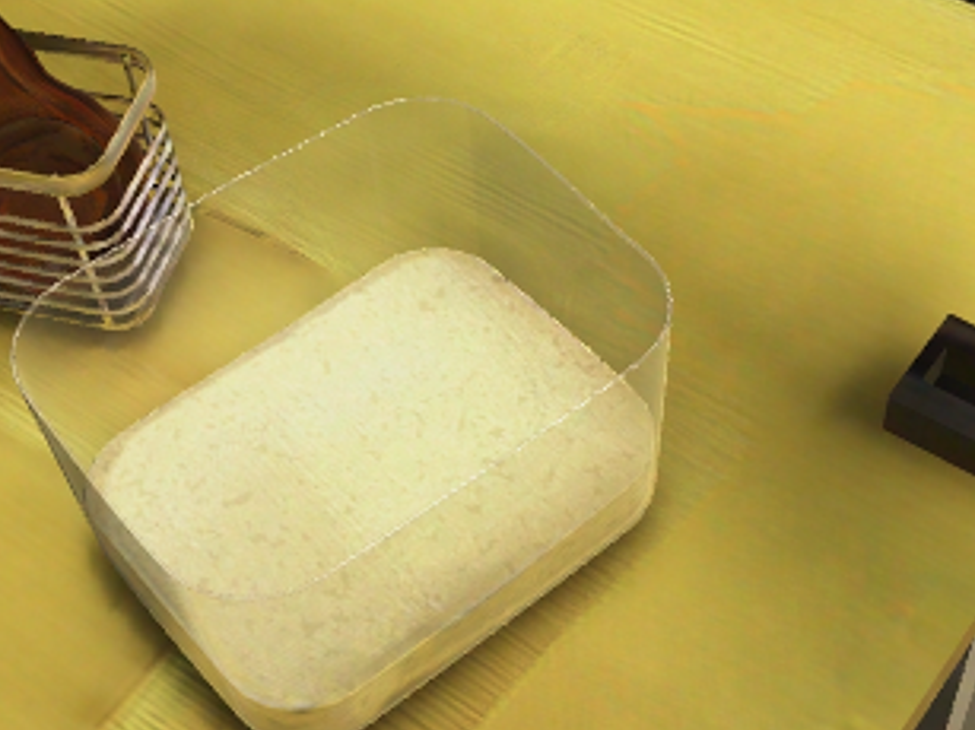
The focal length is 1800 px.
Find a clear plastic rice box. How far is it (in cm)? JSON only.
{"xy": [379, 179], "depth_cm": 69.6}
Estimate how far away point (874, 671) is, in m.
0.642
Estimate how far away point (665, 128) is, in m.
0.808
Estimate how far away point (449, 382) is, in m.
0.689
